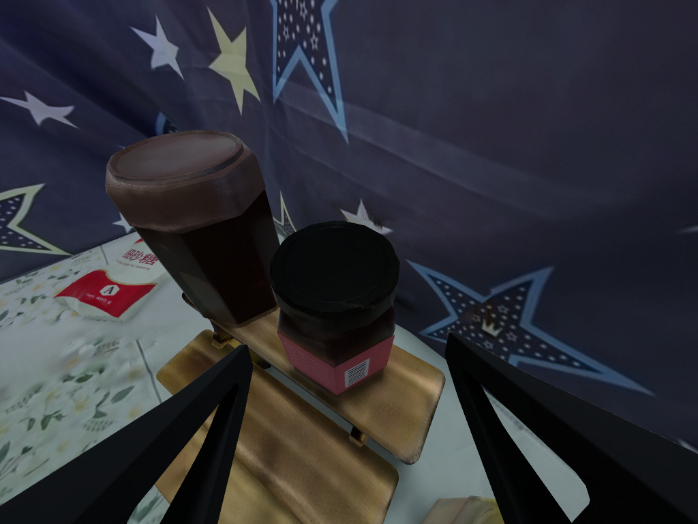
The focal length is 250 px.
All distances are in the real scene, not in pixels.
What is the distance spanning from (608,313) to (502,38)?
7.34 inches

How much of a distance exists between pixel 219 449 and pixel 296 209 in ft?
1.028

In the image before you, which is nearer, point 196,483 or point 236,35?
point 196,483

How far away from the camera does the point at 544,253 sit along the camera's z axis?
17.8cm

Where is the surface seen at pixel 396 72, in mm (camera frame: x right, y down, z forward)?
(30, -118, 155)

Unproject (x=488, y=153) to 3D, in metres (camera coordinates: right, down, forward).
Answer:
(0.085, -0.066, 0.151)

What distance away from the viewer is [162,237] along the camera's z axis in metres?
0.121

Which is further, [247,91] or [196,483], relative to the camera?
[247,91]

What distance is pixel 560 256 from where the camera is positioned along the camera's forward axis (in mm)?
172

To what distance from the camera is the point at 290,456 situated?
0.168m

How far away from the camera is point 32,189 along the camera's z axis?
0.387 meters

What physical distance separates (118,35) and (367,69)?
0.432 meters

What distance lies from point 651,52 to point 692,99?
0.025 metres

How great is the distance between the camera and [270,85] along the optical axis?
0.260m

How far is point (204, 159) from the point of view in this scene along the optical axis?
0.392ft

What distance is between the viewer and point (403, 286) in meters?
0.294

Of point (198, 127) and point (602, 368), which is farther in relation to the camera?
point (198, 127)
